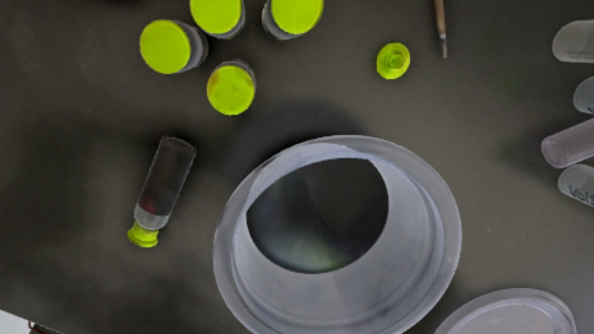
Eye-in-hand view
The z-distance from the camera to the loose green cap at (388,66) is 176 millimeters.
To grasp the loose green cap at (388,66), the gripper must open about 16 millimeters.
